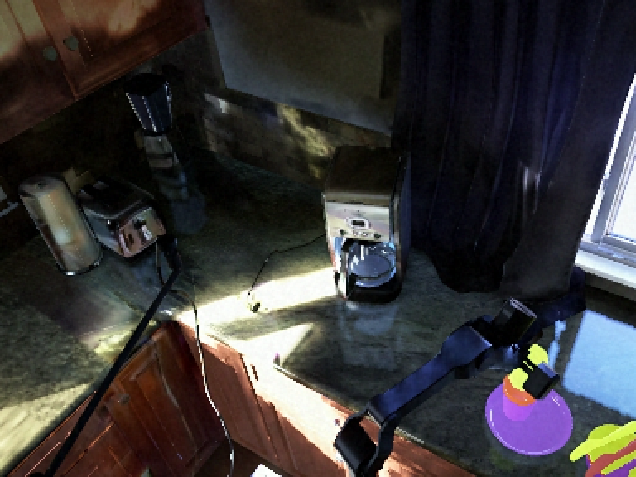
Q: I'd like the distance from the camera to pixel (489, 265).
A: 1.55 m
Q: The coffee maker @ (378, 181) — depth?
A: 1.38 m
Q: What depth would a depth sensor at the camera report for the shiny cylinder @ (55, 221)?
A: 1.64 m
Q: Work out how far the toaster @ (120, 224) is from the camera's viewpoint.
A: 1.68 m
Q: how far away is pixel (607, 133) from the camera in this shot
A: 1.17 m
